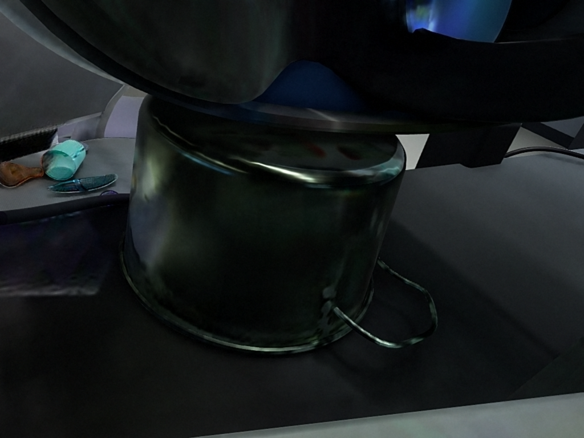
(1) What depth does the camera see the teal cup @ (69, 154) at? [meters] Format: JSON
Solution: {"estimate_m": 0.619}
(2) How far off is the upturned metal pot @ (232, 191) from whoever took this picture? [meters] Format: JSON
Solution: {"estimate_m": 0.099}
(3) How far is the slender dark teal toy @ (80, 182) located from the surface at (167, 315)? [meters] Format: JSON
Solution: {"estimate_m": 0.559}
(4) The teal cup @ (69, 154) and the upturned metal pot @ (232, 191): distance? [meters] Format: JSON
Solution: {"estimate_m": 0.615}
(5) The brown utensil @ (9, 171) is how far from the camera? [meters] Format: JSON
Solution: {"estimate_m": 0.586}
